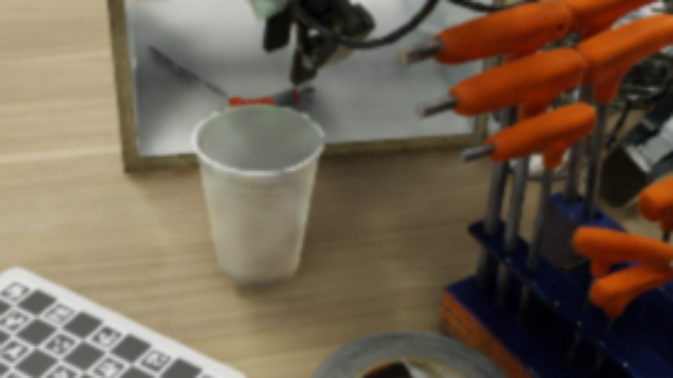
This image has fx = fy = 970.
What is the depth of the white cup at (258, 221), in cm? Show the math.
Physical span ~ 13.0 cm
Edge pixels: (258, 105), (258, 287)
Span in the image = 287 - 105 = 182 px
Depth = focal length * physical span / span in the image = 970 * 13.0 / 182 = 69.3 cm
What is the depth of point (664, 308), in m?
0.601
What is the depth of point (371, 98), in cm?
89.6
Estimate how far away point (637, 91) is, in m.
0.907
